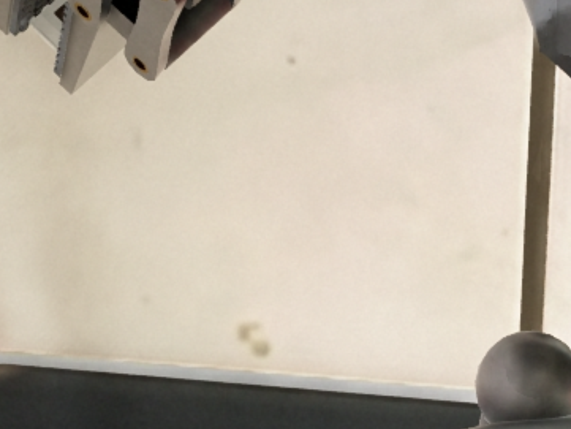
### Which is nearer to us in this shot, pixel (68, 29) or pixel (559, 356)?
pixel (559, 356)

### Distance of pixel (26, 401) from the lens in cm? A rough figure will do.
roughly 96 cm

### Depth estimate for pixel (76, 402), please. Use cm. A rough figure will do.
roughly 96 cm

